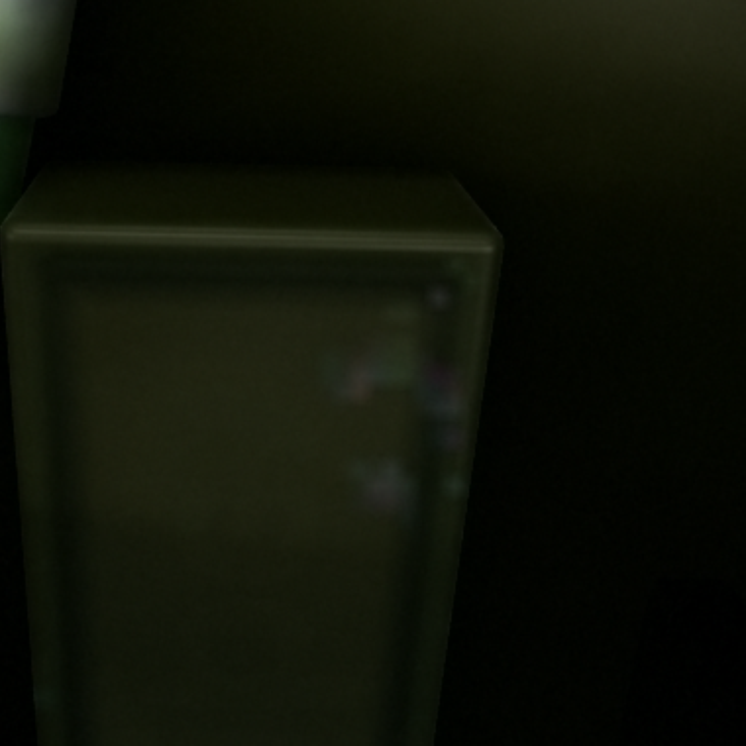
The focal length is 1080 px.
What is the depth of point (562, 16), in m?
0.126
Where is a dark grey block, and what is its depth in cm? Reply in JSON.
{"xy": [326, 328], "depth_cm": 11.1}
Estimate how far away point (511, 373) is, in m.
0.147
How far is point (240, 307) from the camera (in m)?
0.110
